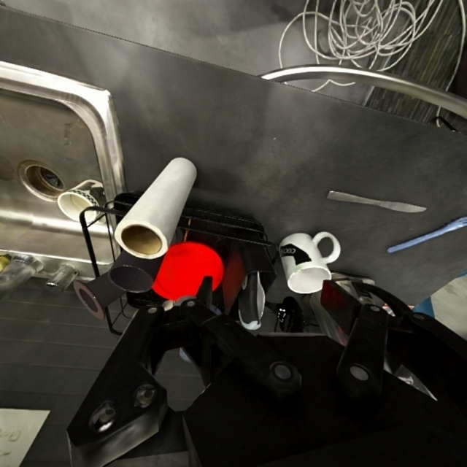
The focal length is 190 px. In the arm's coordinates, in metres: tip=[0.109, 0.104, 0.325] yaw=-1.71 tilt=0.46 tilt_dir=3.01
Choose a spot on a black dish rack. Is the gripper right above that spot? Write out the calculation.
Black dish rack: at (188, 228)
Spot straight below the gripper: (247, 172)
Gap right in the picture ~ -0.091 m
Gap up in the picture ~ -0.041 m
Picture right, in the arm's axes = (cos(yaw), sin(yaw)) = (cos(-1.71), sin(-1.71)) = (-0.139, -0.990)
Picture up, in the arm's axes = (-sin(yaw), cos(yaw)) = (0.990, -0.139)
Move = gap right * picture right + gap up * picture up = -0.091 * (-0.139, -0.990) + (-0.041) * (0.990, -0.139) = (-0.028, 0.096) m
Goal = tip + move = (0.109, 0.104) + (-0.028, 0.096) = (0.081, 0.200) m
Length of the move = sqrt((-0.028)**2 + 0.096**2) = 0.100 m
Lined up (within 0.02 m)? 0.100 >= 0.02, so no
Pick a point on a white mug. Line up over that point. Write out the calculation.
White mug: at (295, 252)
Spot straight below the gripper: (247, 172)
Gap right in the picture ~ 0.110 m
Gap up in the picture ~ -0.145 m
Picture right, in the arm's axes = (cos(yaw), sin(yaw)) = (cos(-1.71), sin(-1.71)) = (-0.139, -0.990)
Picture up, in the arm's axes = (-sin(yaw), cos(yaw)) = (0.990, -0.139)
Move = gap right * picture right + gap up * picture up = 0.110 * (-0.139, -0.990) + (-0.145) * (0.990, -0.139) = (-0.159, -0.089) m
Goal = tip + move = (0.109, 0.104) + (-0.159, -0.089) = (-0.050, 0.015) m
Length of the move = sqrt((-0.159)**2 + (-0.089)**2) = 0.182 m
Lined up to begin with (within 0.02 m)? 0.182 >= 0.02, so no
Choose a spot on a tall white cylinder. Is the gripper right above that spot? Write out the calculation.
Tall white cylinder: at (151, 228)
Spot straight below the gripper: (247, 172)
Gap right in the picture ~ -0.106 m
Gap up in the picture ~ 0.016 m, after correcting for the viewing angle (in raw pixels, the point is below the landing spot)
Picture right, in the arm's axes = (cos(yaw), sin(yaw)) = (cos(-1.71), sin(-1.71)) = (-0.139, -0.990)
Picture up, in the arm's axes = (-sin(yaw), cos(yaw)) = (0.990, -0.139)
Move = gap right * picture right + gap up * picture up = -0.106 * (-0.139, -0.990) + 0.016 * (0.990, -0.139) = (0.031, 0.103) m
Goal = tip + move = (0.109, 0.104) + (0.031, 0.103) = (0.140, 0.207) m
Length of the move = sqrt(0.031**2 + 0.103**2) = 0.108 m
Lined up (within 0.02 m)? 0.108 >= 0.02, so no
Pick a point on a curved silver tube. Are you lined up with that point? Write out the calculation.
Curved silver tube: at (311, 73)
Spot straight below the gripper: (247, 172)
Gap right in the picture ~ 0.102 m
Gap up in the picture ~ 0.150 m
Picture right, in the arm's axes = (cos(yaw), sin(yaw)) = (cos(-1.71), sin(-1.71)) = (-0.139, -0.990)
Picture up, in the arm's axes = (-sin(yaw), cos(yaw)) = (0.990, -0.139)
Move = gap right * picture right + gap up * picture up = 0.102 * (-0.139, -0.990) + 0.150 * (0.990, -0.139) = (0.134, -0.122) m
Goal = tip + move = (0.109, 0.104) + (0.134, -0.122) = (0.243, -0.018) m
Length of the move = sqrt(0.134**2 + (-0.122)**2) = 0.181 m
Lined up (within 0.02 m)? 0.181 >= 0.02, so no
